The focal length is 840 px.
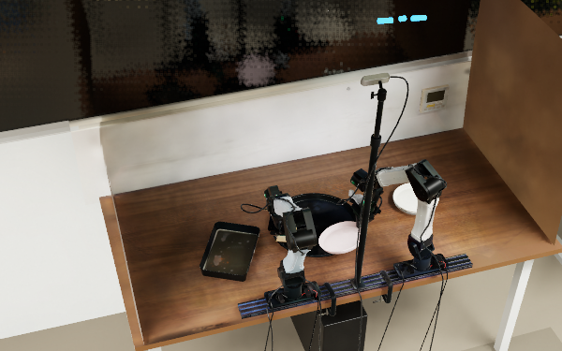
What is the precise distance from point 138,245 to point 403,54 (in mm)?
1347

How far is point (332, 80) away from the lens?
3.50m

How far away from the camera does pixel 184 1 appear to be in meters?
3.08

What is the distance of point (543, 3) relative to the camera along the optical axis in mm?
3587

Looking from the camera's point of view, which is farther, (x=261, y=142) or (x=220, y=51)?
(x=261, y=142)

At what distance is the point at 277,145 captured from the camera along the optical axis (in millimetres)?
3599

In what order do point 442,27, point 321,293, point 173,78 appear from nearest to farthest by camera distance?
point 321,293, point 173,78, point 442,27

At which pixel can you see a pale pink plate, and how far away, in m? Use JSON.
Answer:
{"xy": [343, 232], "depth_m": 3.286}

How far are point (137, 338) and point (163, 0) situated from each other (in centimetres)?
121.2

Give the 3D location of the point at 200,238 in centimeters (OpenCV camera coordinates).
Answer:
(-31.5, 24.7, 331.0)

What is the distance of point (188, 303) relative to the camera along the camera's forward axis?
3054mm

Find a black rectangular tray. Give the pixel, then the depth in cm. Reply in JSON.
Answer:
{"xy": [219, 253], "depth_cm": 323.5}

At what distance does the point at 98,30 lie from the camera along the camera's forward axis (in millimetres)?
3046

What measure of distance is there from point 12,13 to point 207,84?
798 mm

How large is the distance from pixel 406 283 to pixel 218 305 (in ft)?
2.29

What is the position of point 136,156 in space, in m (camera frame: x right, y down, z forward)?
(-0.588, -0.076, 3.412)

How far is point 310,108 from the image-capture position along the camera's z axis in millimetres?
3522

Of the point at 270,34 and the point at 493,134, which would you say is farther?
the point at 493,134

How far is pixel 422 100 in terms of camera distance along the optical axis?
144.13 inches
